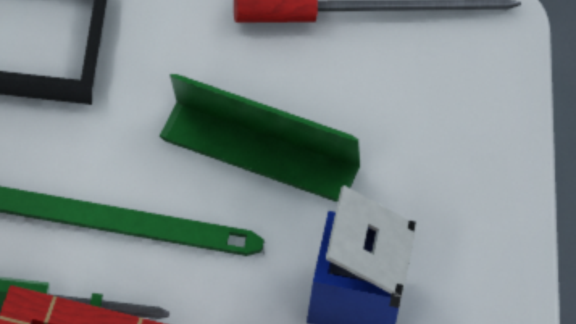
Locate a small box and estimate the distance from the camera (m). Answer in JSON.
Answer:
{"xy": [365, 247], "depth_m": 1.261}

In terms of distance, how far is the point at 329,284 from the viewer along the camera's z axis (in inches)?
48.32

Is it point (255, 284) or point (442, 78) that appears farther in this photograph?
point (442, 78)

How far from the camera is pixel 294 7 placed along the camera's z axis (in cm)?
136.3

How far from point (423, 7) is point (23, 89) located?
0.710 feet

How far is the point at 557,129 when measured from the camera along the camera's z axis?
2.35 metres

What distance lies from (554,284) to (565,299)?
96.0 centimetres

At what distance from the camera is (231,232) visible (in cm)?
129.0

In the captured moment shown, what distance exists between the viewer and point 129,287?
1.27m

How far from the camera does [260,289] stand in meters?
1.27

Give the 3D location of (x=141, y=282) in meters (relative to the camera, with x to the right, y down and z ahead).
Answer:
(-0.071, 0.059, 1.272)

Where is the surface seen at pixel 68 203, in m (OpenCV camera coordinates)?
(-0.108, 0.021, 1.291)

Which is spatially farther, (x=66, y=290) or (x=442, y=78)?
(x=442, y=78)

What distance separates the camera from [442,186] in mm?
1320

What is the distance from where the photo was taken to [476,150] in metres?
1.33

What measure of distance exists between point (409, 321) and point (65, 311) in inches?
7.52

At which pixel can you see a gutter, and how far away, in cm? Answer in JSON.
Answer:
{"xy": [312, 160], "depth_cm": 131.9}

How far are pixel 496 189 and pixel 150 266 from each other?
181mm
